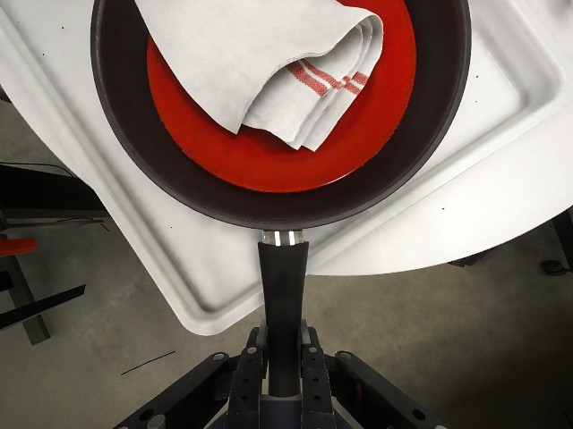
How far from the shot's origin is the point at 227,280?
0.226m

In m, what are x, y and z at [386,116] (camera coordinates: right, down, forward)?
(0.097, -0.095, 0.197)

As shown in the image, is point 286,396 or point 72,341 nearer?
point 286,396

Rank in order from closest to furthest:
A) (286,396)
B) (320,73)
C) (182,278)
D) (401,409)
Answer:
1. (401,409)
2. (286,396)
3. (320,73)
4. (182,278)

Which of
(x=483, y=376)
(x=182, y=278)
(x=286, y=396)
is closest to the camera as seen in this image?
(x=286, y=396)

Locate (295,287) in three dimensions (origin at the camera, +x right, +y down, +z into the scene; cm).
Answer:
(0.7, 5.6, 15.6)

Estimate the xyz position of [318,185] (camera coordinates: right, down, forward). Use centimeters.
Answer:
(3.0, -2.8, 19.4)

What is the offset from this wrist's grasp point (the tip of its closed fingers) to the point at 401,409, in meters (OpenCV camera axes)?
(0.049, -0.015, -0.083)

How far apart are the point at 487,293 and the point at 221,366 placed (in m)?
1.300

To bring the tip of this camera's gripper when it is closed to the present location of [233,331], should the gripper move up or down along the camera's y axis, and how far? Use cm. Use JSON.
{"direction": "down", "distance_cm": 45.1}

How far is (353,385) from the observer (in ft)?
0.362

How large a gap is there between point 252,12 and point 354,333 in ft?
3.661

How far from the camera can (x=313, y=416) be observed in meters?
0.074

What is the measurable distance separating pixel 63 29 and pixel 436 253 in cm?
48.6

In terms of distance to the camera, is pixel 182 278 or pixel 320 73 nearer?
pixel 320 73

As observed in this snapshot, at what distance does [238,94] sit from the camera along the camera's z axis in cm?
17.5

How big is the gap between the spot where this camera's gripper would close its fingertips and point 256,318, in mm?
886

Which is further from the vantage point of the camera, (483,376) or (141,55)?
(483,376)

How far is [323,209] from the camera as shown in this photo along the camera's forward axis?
0.189 meters

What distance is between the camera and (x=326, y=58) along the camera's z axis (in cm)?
19.8

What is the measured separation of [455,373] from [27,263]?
2.065 m

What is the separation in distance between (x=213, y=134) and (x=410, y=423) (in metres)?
0.238

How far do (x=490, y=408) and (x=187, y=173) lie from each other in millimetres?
1586

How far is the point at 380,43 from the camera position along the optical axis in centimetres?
19.2

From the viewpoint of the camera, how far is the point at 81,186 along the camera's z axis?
0.454 metres

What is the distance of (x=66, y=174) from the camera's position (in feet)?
3.123

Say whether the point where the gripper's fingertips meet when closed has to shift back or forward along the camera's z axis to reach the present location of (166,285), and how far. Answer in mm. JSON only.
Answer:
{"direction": "forward", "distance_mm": 34}
